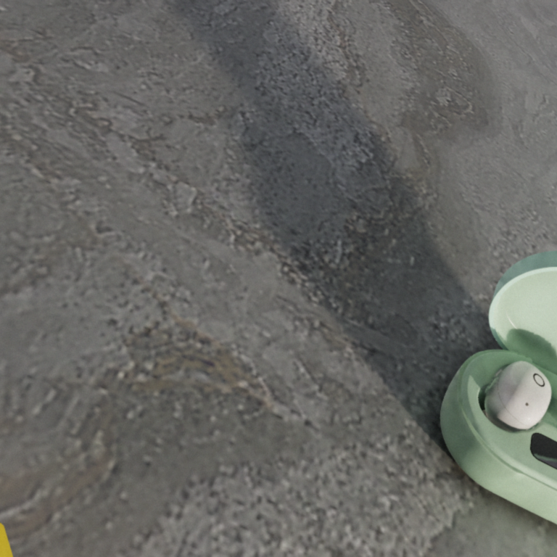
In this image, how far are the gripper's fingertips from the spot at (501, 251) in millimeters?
205

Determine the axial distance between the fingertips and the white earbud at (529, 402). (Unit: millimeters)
99

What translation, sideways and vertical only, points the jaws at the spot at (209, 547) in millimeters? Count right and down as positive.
(-28, 64)

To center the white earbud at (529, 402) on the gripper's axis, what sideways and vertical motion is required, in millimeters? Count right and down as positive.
(47, 56)

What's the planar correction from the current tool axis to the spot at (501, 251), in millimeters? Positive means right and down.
(55, 60)

